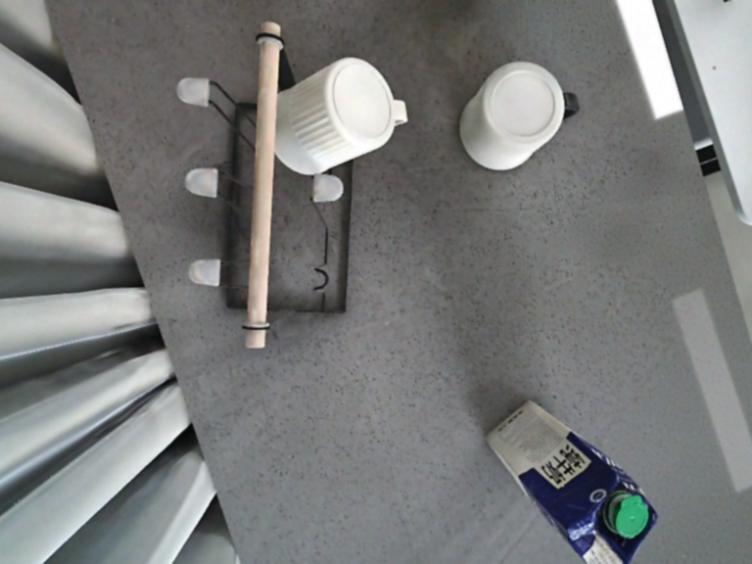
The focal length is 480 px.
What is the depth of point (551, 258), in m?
0.564
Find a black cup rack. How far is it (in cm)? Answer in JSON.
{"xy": [198, 183], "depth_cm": 37.1}
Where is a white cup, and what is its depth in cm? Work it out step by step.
Position in the image: (499, 117)
Edges: (469, 154), (553, 76)
Apparent size = √((553 - 469)² + (154 - 76)²) = 115 px
True size ≈ 11.8 cm
Depth = focal length · true size / apparent size = 480 · 11.8 / 115 = 49.3 cm
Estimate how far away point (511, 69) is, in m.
0.471
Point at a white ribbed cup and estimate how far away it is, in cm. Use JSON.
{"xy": [305, 141], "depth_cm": 41.3}
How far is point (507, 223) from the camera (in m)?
0.559
